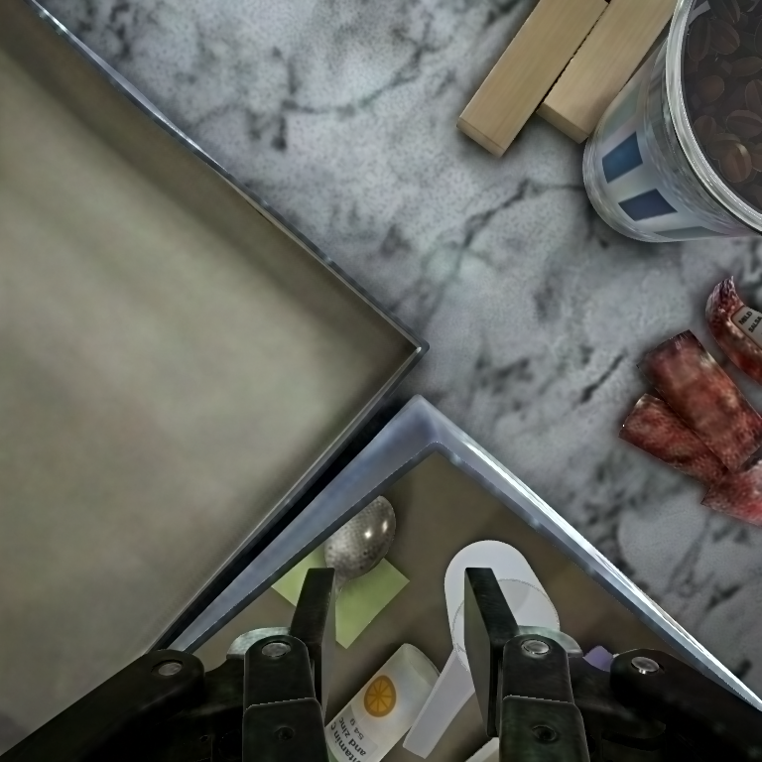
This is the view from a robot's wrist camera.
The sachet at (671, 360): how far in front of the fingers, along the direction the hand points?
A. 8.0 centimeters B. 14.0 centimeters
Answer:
B
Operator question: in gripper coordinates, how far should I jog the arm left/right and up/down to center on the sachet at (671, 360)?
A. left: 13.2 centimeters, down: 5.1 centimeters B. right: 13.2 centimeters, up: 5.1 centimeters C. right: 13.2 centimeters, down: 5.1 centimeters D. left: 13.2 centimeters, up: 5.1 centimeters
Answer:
B
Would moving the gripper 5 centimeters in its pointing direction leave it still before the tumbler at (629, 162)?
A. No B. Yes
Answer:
B
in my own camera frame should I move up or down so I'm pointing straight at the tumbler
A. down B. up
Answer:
B
